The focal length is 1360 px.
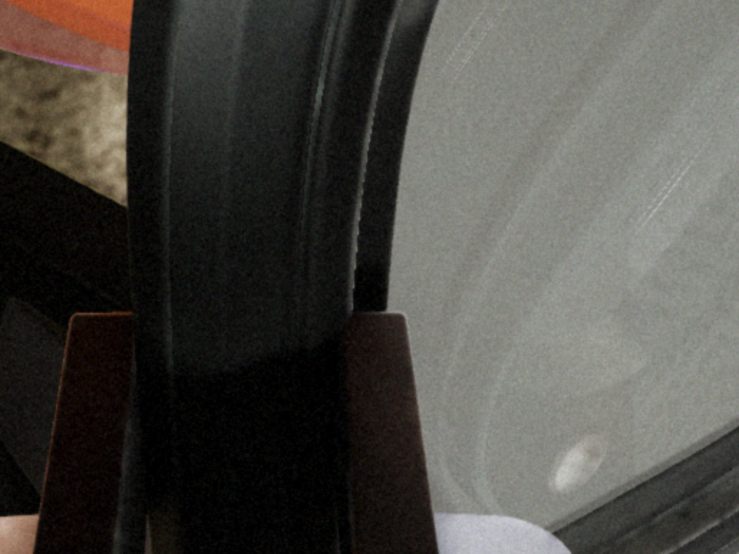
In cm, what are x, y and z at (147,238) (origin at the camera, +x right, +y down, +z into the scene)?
(-2.0, -0.3, 12.0)

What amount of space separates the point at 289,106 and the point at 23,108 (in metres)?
0.153

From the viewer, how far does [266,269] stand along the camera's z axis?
0.124 m

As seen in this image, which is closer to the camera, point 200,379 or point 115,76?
point 200,379

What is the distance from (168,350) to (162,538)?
0.028 meters

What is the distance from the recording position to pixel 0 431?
422 millimetres

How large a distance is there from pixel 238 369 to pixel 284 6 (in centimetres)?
3.7

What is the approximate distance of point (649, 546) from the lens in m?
0.218

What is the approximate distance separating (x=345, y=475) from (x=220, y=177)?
3.1 centimetres

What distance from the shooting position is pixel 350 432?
0.399 ft

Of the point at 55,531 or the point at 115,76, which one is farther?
the point at 115,76

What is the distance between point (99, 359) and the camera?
12.7 centimetres

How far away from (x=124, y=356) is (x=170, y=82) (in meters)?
0.030

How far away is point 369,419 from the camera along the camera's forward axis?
0.404 ft

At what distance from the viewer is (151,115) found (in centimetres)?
11.2

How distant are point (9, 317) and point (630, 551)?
277 millimetres

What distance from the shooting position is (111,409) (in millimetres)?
122

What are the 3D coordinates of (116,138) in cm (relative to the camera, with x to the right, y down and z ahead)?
(-5.1, -2.8, 27.1)

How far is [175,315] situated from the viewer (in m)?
0.123

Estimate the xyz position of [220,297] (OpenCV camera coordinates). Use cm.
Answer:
(-1.4, 0.2, 12.3)
